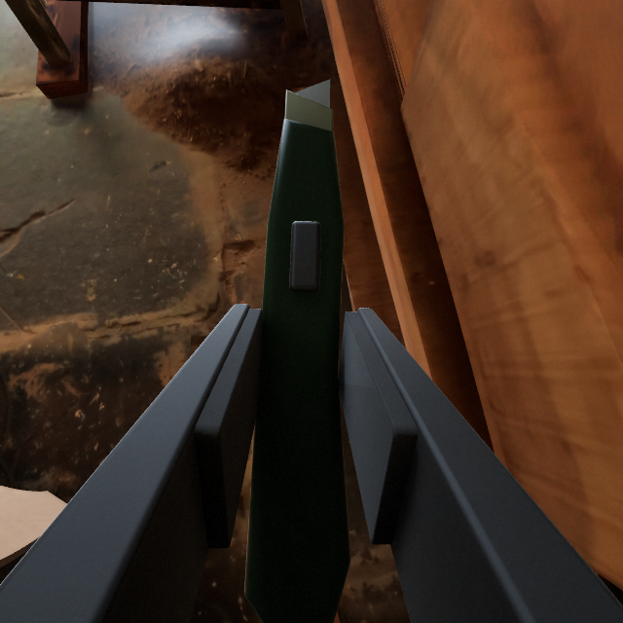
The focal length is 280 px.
**Question:** Camera distance of pixel (418, 251)? Tell me briefly.
**Answer:** Maybe 374 mm.

**Question:** I want the one farther from the camera, pixel (350, 401) or pixel (620, 346). Tell me briefly.
**Answer:** Pixel (620, 346) is the farther one.

**Question:** Depth ordering question: pixel (518, 421) in front of the green utility knife @ (315, 536) relative to the camera?
**Answer:** no

**Question:** Could you check which is nearer to the camera, pixel (268, 230) or pixel (586, 543)? Tell me briefly.
**Answer:** Pixel (268, 230), by the look of it.

**Question:** Checking: how far is pixel (620, 346) from the green utility knife @ (315, 536)? Tell me briefly.
**Answer:** The distance is about 199 mm.

**Question:** How far are pixel (418, 251) and pixel (586, 543) from each other? Tell me briefly.
**Answer:** Around 303 mm.

